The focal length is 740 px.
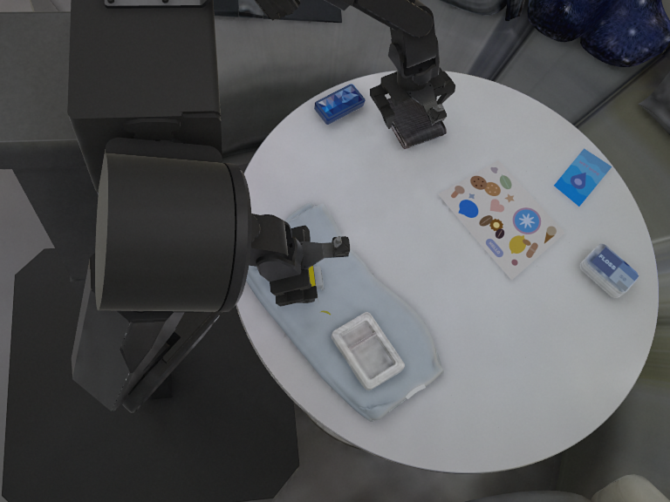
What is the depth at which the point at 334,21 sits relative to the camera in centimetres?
182.0

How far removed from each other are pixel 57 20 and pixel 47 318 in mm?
1070

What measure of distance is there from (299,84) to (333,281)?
676 millimetres

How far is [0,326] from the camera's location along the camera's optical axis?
6.194 ft

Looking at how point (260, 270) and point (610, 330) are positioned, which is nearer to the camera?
point (260, 270)

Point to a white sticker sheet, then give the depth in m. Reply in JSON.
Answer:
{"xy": [491, 195], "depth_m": 1.408}

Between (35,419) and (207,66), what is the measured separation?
1223 millimetres

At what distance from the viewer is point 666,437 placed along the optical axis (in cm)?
149.2

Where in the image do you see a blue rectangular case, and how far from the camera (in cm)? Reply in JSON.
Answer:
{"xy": [345, 103], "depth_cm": 143.2}

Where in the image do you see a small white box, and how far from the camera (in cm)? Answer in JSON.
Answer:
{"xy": [598, 262], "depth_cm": 134.0}

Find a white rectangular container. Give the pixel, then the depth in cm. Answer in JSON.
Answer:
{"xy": [376, 353], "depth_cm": 122.8}

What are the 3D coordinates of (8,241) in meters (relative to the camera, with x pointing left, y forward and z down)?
(0.873, 1.982, -0.024)

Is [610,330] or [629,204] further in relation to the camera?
[629,204]

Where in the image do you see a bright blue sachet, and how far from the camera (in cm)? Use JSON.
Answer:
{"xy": [574, 187], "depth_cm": 143.6}

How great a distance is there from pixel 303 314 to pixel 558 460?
0.99 metres

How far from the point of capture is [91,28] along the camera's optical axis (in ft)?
1.91

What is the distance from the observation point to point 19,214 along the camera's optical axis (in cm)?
201.7

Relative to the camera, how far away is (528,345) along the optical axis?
1294mm

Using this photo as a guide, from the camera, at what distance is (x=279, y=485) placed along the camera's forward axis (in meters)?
1.57

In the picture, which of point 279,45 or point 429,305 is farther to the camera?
point 279,45

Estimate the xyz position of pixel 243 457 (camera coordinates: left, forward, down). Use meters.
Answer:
(0.194, 1.581, 0.442)

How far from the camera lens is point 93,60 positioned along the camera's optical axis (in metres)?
0.57
